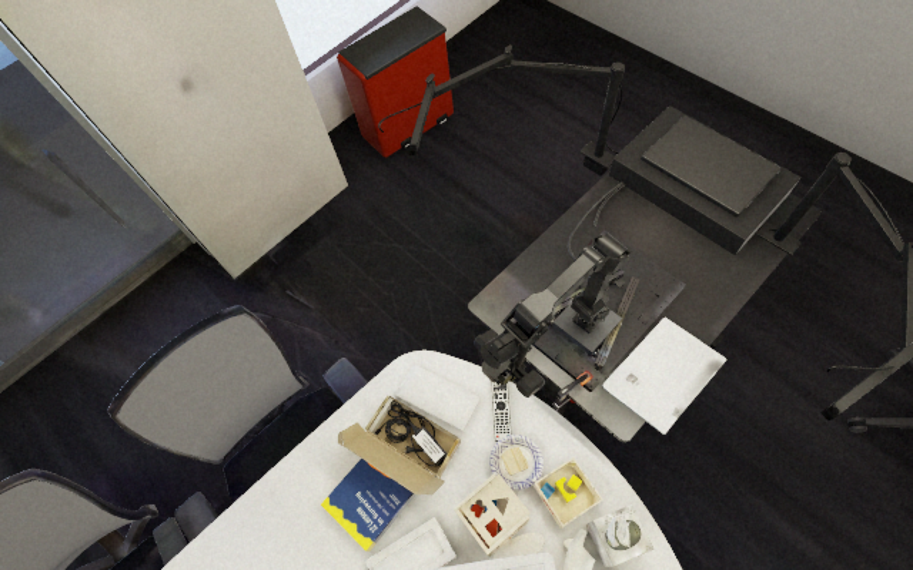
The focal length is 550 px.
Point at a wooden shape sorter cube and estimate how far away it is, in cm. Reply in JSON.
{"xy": [492, 488], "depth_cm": 145.0}
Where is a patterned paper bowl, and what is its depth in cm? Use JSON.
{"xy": [497, 451], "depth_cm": 158.8}
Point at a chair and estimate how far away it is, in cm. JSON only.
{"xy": [253, 385], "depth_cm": 178.4}
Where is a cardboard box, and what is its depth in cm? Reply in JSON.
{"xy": [377, 453], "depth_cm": 154.9}
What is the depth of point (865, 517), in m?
2.125
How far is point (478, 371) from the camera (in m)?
1.738
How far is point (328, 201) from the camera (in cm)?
304.6
